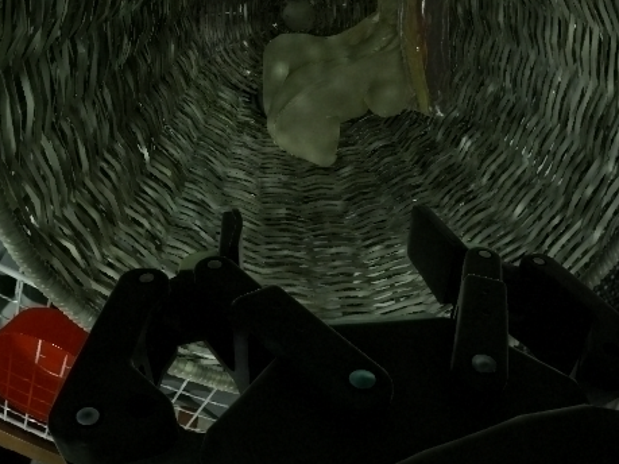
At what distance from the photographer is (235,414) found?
2.82 inches

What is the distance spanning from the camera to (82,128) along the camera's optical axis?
168 millimetres

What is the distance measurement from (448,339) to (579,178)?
16.1cm

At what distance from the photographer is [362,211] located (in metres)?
0.300

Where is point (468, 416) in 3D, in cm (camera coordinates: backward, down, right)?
(-7.3, 3.4, 3.1)

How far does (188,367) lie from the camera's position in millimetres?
195

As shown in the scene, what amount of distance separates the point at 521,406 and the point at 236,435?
2.16 inches

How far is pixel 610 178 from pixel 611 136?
0.80 inches

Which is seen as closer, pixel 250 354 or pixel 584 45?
pixel 250 354

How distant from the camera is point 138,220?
0.214 meters

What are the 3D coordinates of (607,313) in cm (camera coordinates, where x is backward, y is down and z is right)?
(-9.8, 2.2, 8.3)

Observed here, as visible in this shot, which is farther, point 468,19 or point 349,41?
point 349,41

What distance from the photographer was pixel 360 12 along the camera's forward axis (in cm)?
33.9

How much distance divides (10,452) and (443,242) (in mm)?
2028

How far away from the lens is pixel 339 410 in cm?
7.0

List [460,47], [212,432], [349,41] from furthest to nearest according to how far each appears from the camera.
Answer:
1. [349,41]
2. [460,47]
3. [212,432]

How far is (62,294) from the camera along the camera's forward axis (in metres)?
0.149
